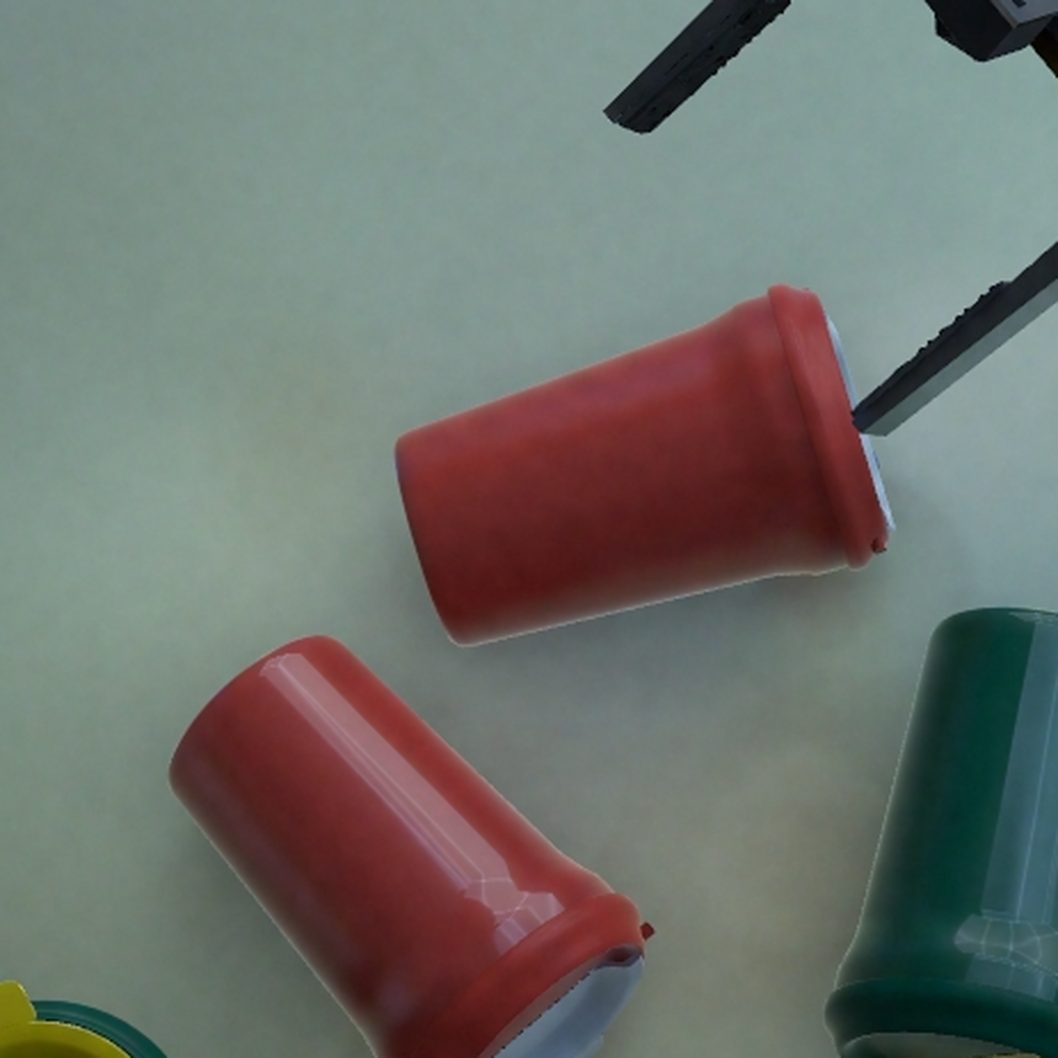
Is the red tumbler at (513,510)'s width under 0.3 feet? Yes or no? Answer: Yes.
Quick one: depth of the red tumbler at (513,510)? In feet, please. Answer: 4.6 feet.
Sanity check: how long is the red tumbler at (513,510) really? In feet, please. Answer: 0.4 feet.
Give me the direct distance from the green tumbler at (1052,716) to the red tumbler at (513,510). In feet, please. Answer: 0.6 feet.
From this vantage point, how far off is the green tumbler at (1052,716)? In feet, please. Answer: 4.5 feet.
